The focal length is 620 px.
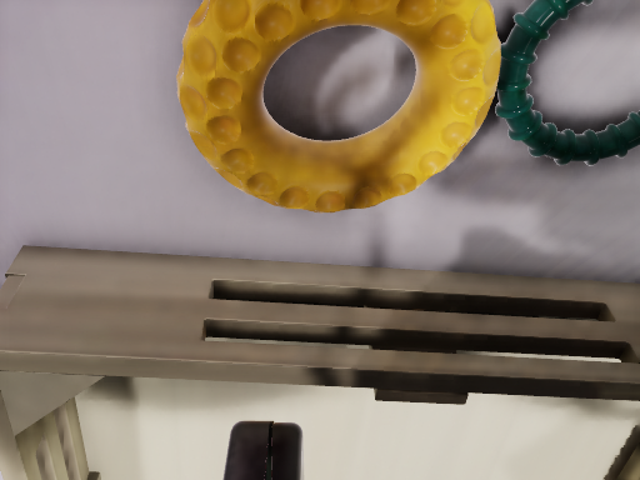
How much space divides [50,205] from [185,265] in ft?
0.167

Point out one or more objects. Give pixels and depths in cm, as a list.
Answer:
- thin green ring (566, 151): 19.6 cm
- thick orange-yellow ring (273, 166): 17.7 cm

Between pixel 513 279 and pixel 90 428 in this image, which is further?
pixel 90 428

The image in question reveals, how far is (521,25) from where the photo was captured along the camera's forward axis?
0.174m

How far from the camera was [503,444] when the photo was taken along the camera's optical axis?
11.63 inches

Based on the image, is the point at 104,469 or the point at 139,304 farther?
the point at 104,469

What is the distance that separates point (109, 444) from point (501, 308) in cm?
19.0

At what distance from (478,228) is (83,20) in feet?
0.484

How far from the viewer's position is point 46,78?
190mm

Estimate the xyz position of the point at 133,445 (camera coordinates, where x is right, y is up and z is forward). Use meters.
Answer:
(-0.088, -0.096, 0.290)

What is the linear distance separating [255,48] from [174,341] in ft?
0.312

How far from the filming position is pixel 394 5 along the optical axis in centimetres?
14.3

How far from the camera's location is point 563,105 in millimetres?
199

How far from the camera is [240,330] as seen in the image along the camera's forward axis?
207 mm

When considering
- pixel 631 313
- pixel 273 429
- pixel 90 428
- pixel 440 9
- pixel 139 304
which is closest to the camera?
pixel 273 429

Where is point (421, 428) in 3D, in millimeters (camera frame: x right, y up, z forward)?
(47, -87, 287)

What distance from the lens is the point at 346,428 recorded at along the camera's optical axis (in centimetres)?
28.6

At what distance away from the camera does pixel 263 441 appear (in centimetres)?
9.9
